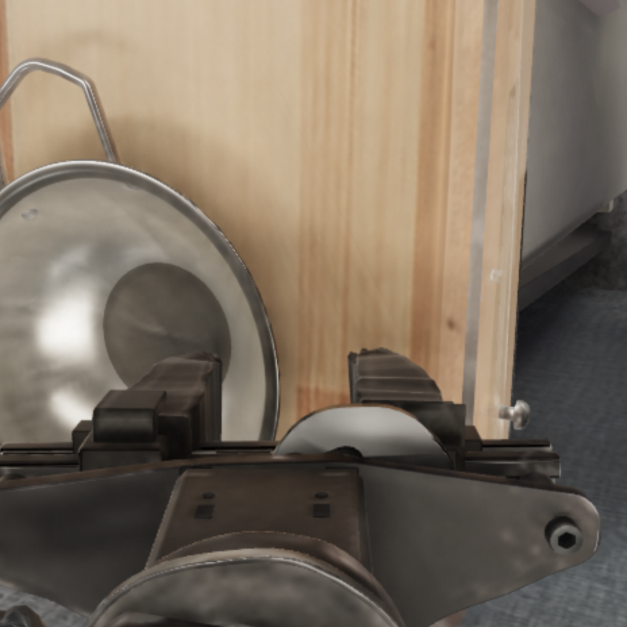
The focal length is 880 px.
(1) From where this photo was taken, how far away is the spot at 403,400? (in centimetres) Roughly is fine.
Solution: Somewhere near 15 cm.
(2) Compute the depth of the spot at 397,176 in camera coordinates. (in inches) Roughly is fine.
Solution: Depth: 8 in.
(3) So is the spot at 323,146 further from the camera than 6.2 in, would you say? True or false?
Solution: true
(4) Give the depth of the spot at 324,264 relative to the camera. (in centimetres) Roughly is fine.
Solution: It's roughly 22 cm from the lens.
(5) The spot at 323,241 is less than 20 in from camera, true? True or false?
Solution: true
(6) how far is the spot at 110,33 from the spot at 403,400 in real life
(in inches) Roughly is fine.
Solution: ~5 in
